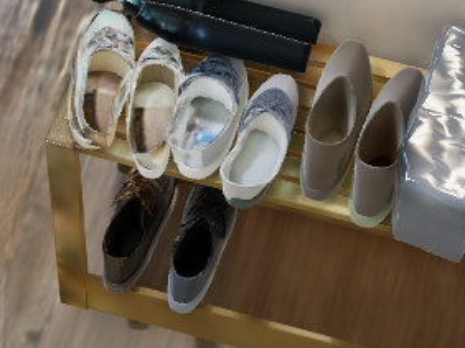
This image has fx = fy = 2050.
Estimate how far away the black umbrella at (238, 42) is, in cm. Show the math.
Physical span: about 25.3 cm
Endpoints: (137, 14), (307, 62)
Span in the image = sqrt((307 - 137)^2 + (62 - 14)^2) = 177 px
Distance from the camera = focal length * physical span / span in the image = 2050 * 25.3 / 177 = 293.0 cm
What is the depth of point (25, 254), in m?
3.270
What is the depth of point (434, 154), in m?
2.683
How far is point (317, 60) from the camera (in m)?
2.960
